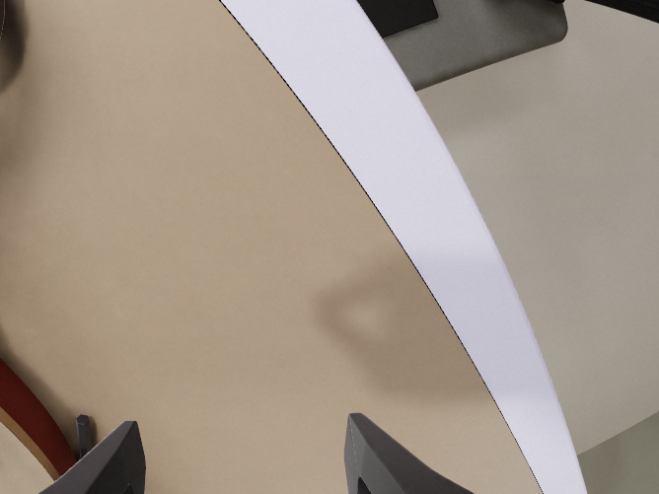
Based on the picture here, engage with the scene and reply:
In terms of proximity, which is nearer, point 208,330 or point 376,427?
point 376,427

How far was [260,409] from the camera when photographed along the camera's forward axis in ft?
0.74

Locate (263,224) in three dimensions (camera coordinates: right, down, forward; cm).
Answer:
(-2.2, -0.8, 17.3)

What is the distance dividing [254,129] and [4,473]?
203mm

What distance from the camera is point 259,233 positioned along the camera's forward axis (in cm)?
17.5

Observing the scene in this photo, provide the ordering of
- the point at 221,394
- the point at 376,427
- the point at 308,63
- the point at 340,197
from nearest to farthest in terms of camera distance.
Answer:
1. the point at 376,427
2. the point at 308,63
3. the point at 340,197
4. the point at 221,394

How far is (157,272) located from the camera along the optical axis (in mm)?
178

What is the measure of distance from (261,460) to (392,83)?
0.20 metres

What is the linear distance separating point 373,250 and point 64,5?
13.2cm

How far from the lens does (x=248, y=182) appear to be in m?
0.16

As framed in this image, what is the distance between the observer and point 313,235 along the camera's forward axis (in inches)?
7.00

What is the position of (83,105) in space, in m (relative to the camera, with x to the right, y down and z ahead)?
(-0.074, -0.046, 0.141)

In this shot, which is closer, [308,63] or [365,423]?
[365,423]

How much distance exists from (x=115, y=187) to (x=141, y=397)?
106 millimetres

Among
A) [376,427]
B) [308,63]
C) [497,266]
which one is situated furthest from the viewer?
[497,266]

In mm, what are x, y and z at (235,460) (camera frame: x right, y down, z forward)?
(-48, 112, 246)

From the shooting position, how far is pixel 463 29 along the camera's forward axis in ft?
2.98

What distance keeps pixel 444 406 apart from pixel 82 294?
0.17 metres

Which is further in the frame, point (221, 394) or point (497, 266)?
point (221, 394)

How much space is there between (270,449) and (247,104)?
0.17m

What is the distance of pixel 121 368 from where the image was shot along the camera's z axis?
0.20 metres

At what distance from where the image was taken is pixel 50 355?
19.3 centimetres

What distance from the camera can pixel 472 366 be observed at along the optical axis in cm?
22.5
